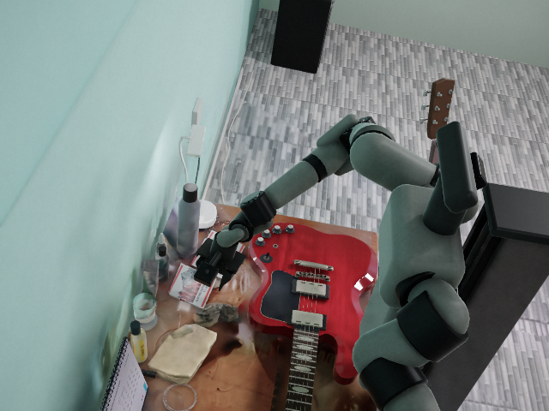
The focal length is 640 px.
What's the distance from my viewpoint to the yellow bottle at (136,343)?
133 cm.
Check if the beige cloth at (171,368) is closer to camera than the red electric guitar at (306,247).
Yep.
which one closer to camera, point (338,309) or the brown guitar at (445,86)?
Point (338,309).
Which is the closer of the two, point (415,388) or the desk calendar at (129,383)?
Point (415,388).
